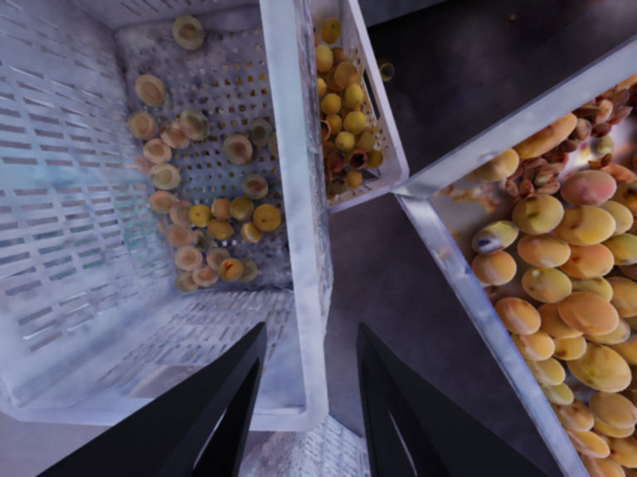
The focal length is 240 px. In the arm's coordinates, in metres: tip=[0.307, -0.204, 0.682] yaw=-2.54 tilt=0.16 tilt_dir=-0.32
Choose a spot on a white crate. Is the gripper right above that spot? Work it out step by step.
White crate: at (51, 368)
Spot straight below the gripper: (339, 201)
Error right in the picture ≈ -0.328 m
Error up in the picture ≈ -0.173 m
Picture right, in the arm's axes = (cos(yaw), sin(yaw)) = (cos(-2.54), sin(-2.54)) = (-0.824, -0.566)
Picture up, in the arm's axes = (-sin(yaw), cos(yaw)) = (0.566, -0.824)
Move = error right · picture right + error up · picture up = -0.328 · (-0.824, -0.566) + (-0.173) · (0.566, -0.824) = (0.172, 0.328) m
Target = tip + move = (0.307, -0.204) + (0.172, 0.328) = (0.479, 0.124) m
Length of the move = √(0.172² + 0.328²) = 0.370 m
Lined up (within 0.02 m)? 0.370 ≥ 0.02, so no
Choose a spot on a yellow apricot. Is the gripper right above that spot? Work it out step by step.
Yellow apricot: at (540, 209)
Spot straight below the gripper: (339, 201)
Error right in the picture ≈ 0.216 m
Error up in the picture ≈ 0.048 m (measured parallel to the ground, though from here the point appears below the landing spot)
Picture right, in the arm's axes = (cos(yaw), sin(yaw)) = (cos(-2.54), sin(-2.54)) = (-0.824, -0.566)
Picture up, in the arm's axes = (-sin(yaw), cos(yaw)) = (0.566, -0.824)
Move = error right · picture right + error up · picture up = 0.216 · (-0.824, -0.566) + 0.048 · (0.566, -0.824) = (-0.151, -0.162) m
Target = tip + move = (0.307, -0.204) + (-0.151, -0.162) = (0.156, -0.366) m
Length of the move = √((-0.151)² + (-0.162)²) = 0.221 m
Lined up (within 0.02 m)? 0.221 ≥ 0.02, so no
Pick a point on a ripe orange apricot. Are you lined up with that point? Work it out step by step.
Ripe orange apricot: at (600, 312)
Spot straight below the gripper: (339, 201)
Error right in the picture ≈ 0.280 m
Error up in the picture ≈ -0.049 m
Picture right, in the arm's axes = (cos(yaw), sin(yaw)) = (cos(-2.54), sin(-2.54)) = (-0.824, -0.566)
Picture up, in the arm's axes = (-sin(yaw), cos(yaw)) = (0.566, -0.824)
Move = error right · picture right + error up · picture up = 0.280 · (-0.824, -0.566) + (-0.049) · (0.566, -0.824) = (-0.258, -0.118) m
Target = tip + move = (0.307, -0.204) + (-0.258, -0.118) = (0.049, -0.322) m
Length of the move = √((-0.258)² + (-0.118)²) = 0.284 m
Lined up (within 0.02 m)? 0.284 ≥ 0.02, so no
